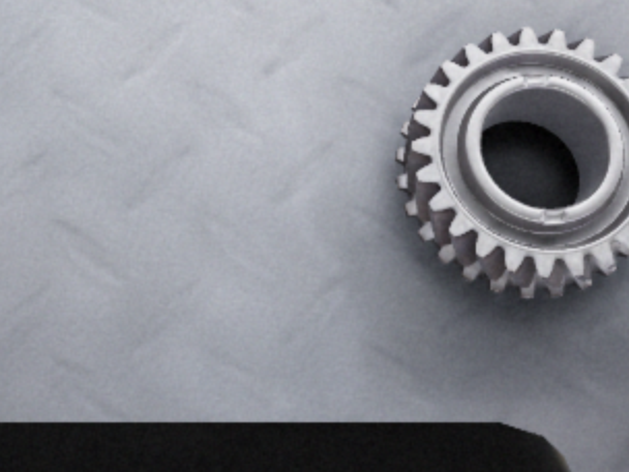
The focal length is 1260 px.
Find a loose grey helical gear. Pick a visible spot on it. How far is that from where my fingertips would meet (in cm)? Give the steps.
Where the fingertips would meet: at (276, 259), depth: about 11.1 cm
Loose grey helical gear: at (611, 131), depth: about 31.9 cm
Ahead = object depth - fingertip depth = 31.9 - 11.1 = 20.8 cm
Right of the fingertips: about 10.0 cm
Down from the fingertips: about -1.4 cm
Total distance = sqrt(ahead^2 + right^2 + down^2) = sqrt(20.8^2 + 10.0^2 + (-1.4)^2) = 23.1 cm
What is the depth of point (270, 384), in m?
0.329
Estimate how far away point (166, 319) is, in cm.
33.4
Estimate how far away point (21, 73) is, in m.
0.357
